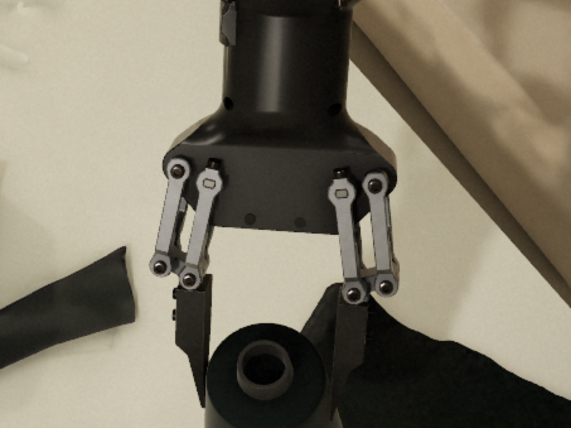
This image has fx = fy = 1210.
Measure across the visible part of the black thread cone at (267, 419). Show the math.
Physical size: about 6.3 cm
Endpoints: (204, 419), (340, 419)
Size in pixels = 340 - 204 = 136 px
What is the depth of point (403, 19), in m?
1.138
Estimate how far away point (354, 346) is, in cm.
50.0
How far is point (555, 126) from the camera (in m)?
0.995
